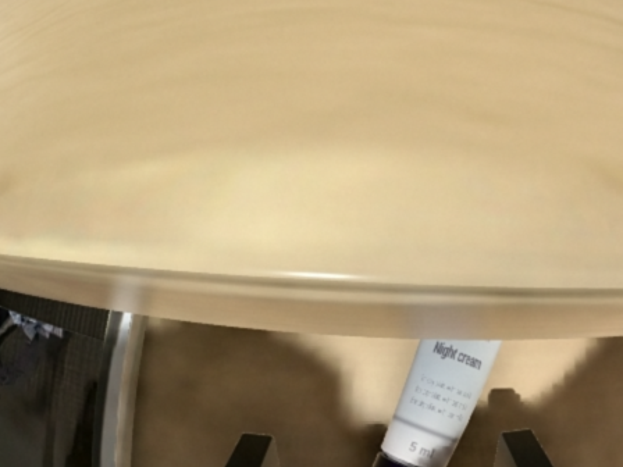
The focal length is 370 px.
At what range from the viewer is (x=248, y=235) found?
3.3 centimetres

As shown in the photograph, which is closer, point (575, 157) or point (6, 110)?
point (575, 157)

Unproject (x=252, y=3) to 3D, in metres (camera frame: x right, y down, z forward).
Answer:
(-0.010, -0.035, 0.050)

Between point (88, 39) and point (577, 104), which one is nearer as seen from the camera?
point (577, 104)

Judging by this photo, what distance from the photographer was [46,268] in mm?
41

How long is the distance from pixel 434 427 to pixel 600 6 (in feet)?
0.312

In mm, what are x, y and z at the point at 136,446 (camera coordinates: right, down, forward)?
(-64, 72, 107)

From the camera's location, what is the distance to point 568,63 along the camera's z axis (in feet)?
0.119

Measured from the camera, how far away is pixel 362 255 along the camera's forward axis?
0.100 feet

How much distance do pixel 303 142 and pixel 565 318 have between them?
1.42 inches

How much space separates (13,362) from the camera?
2.861 ft

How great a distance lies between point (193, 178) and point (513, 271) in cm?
3.1

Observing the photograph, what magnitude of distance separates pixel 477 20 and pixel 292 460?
11.6 cm

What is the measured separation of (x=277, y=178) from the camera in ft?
0.115

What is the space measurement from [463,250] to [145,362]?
0.403 ft

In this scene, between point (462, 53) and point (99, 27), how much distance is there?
66mm

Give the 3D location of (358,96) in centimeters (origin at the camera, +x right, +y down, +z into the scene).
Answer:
(0.5, -1.5, 3.8)

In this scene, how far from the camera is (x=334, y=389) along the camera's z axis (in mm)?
105

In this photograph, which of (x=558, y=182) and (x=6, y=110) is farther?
(x=6, y=110)

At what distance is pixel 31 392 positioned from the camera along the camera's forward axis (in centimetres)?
83.6

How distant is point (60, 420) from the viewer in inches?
31.06
